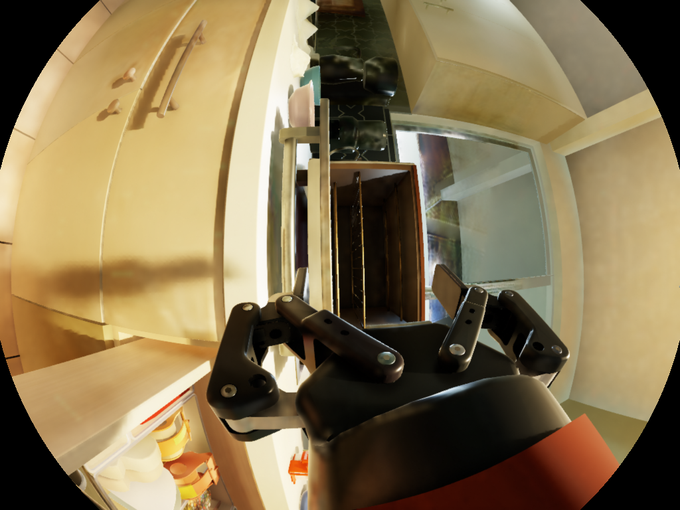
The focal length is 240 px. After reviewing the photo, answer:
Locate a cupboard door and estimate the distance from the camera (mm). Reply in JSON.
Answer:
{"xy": [78, 232], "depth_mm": 227}

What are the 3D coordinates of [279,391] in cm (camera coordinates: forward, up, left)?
(7.0, -4.6, 2.0)

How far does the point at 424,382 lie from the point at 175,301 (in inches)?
10.50

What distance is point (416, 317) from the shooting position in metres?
0.447

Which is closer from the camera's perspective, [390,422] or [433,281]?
[390,422]

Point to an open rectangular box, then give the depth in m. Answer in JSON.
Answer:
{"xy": [344, 254], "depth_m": 0.733}

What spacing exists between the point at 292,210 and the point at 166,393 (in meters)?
0.222

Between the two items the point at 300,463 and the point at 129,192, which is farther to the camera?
the point at 300,463

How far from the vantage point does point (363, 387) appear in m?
0.067

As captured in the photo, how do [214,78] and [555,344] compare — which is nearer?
[555,344]

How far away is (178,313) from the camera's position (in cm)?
22.6

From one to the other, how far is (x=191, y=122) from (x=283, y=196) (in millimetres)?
175

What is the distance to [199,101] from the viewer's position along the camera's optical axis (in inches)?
9.71

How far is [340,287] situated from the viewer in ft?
2.383

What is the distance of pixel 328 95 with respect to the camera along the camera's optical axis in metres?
0.836

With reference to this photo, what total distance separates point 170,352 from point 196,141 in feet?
0.873

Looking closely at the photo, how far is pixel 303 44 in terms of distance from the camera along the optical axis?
44.9 centimetres

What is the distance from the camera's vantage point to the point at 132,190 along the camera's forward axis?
0.770 ft

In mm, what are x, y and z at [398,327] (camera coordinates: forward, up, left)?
(95, -30, -24)
